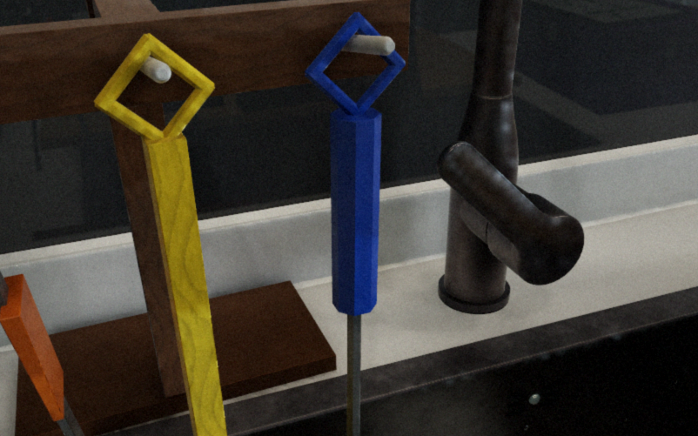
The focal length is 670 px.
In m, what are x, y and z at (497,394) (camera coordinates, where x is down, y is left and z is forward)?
(0.105, -0.088, 0.393)

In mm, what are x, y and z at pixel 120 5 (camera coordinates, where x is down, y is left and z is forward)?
(-71, 76, 223)

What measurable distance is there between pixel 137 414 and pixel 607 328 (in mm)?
280

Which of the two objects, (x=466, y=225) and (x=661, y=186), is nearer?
(x=466, y=225)

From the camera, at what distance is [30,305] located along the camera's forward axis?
7.88 inches

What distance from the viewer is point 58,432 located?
0.329m

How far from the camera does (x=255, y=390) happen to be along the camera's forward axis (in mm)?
366

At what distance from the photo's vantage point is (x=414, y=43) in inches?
16.89

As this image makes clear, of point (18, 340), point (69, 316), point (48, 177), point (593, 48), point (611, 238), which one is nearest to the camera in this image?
point (18, 340)

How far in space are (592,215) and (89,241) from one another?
37.5 centimetres

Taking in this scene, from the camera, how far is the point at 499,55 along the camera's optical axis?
36.7cm

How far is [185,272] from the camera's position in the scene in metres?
0.206

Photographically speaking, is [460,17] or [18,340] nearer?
[18,340]

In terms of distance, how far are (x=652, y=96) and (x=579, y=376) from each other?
0.236 meters

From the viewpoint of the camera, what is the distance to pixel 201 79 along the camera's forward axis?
7.26 inches

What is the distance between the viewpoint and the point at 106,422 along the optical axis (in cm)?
33.8

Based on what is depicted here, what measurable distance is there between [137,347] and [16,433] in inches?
3.12
